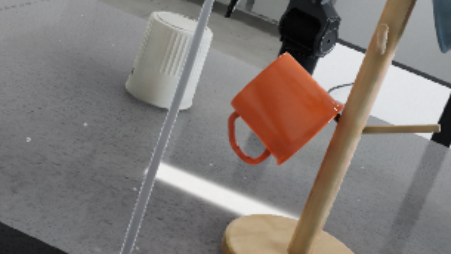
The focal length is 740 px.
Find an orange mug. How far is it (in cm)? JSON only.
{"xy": [277, 95], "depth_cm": 58.4}
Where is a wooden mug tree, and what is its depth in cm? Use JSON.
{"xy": [252, 245], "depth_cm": 62.1}
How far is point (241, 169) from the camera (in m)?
0.792
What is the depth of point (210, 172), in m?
0.757
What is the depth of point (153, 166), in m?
0.472
